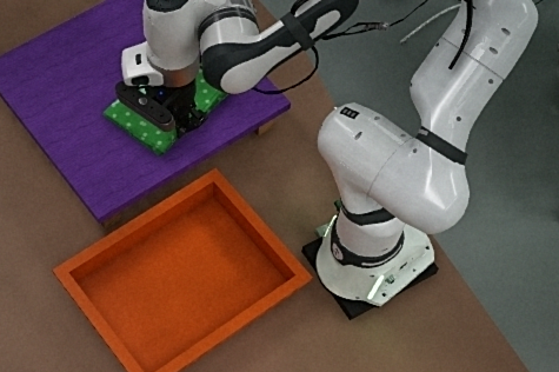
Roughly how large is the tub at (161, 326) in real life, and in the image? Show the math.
Physical span ≈ 37.4 cm
Edge pixels: (98, 333), (261, 220)
Span in the image = √((261 − 98)² + (333 − 220)²) = 198 px
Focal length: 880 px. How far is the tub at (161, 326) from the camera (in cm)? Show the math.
Distance = focal length × physical span ÷ span in the image = 880 × 37.4 ÷ 198 = 166.2 cm
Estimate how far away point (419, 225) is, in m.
1.308
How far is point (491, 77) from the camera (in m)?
1.242
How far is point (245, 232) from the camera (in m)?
1.701
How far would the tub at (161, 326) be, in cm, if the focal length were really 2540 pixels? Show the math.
Distance = focal length × physical span ÷ span in the image = 2540 × 37.4 ÷ 198 = 479.8 cm
